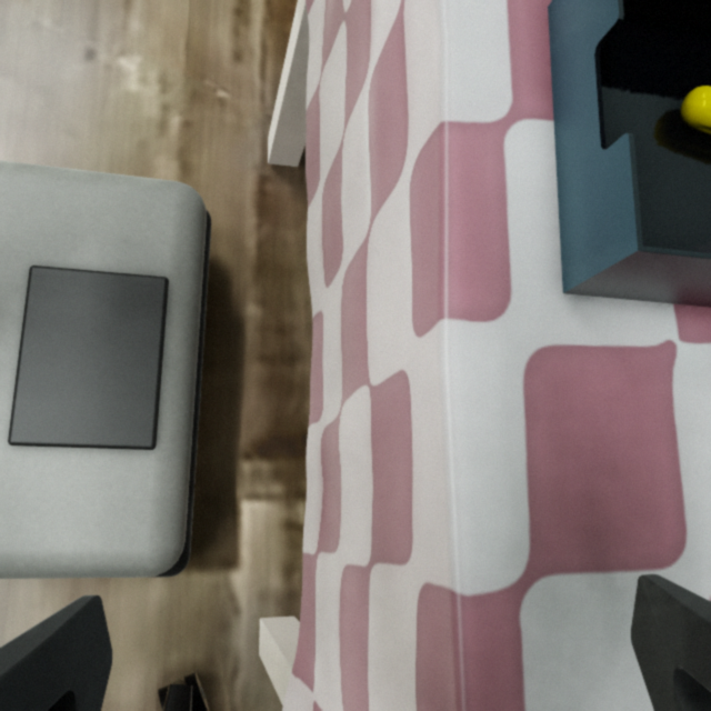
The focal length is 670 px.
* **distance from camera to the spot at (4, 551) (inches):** 27.1
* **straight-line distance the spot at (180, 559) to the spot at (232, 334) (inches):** 13.2
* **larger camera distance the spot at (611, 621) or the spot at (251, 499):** spot at (251, 499)
